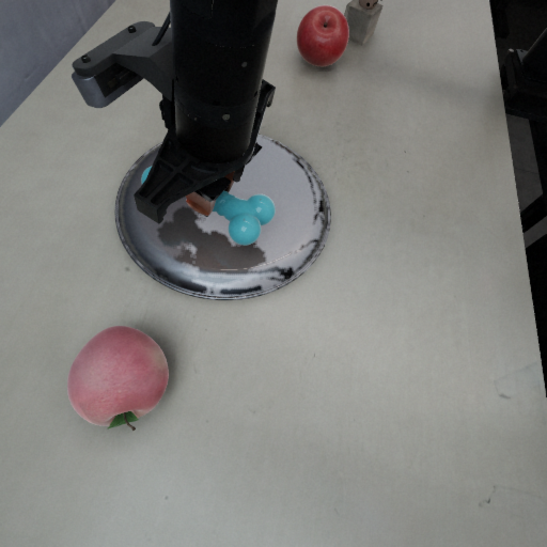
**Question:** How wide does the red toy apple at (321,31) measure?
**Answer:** The physical width of the red toy apple at (321,31) comes out to 8 centimeters.

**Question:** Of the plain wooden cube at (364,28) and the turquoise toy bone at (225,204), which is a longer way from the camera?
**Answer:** Between the turquoise toy bone at (225,204) and the plain wooden cube at (364,28), the one that lies farther from the camera is the plain wooden cube.

